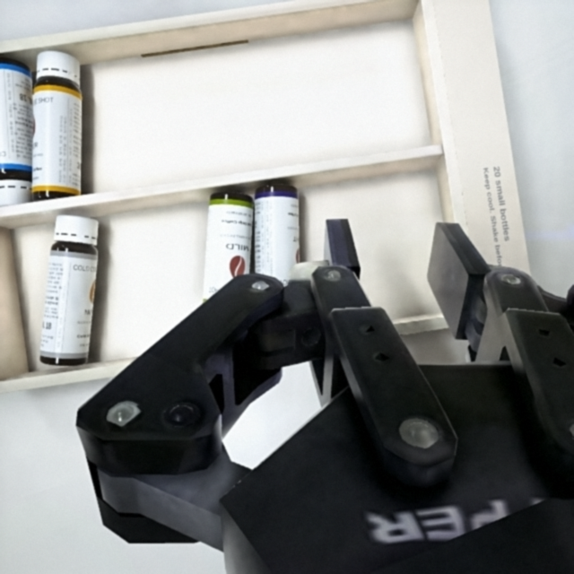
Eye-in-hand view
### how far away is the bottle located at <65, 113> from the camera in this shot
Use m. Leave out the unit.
0.269

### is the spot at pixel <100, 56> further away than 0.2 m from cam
Yes

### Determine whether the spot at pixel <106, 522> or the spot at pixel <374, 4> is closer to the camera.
spot at pixel <106, 522>

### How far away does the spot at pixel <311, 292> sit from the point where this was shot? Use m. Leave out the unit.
0.130

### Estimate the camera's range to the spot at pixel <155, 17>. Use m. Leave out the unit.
0.295

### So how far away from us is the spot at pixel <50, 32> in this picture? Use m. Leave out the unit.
0.294

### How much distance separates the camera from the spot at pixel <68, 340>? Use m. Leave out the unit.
0.266

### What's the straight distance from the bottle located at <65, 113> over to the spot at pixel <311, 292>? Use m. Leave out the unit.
0.207

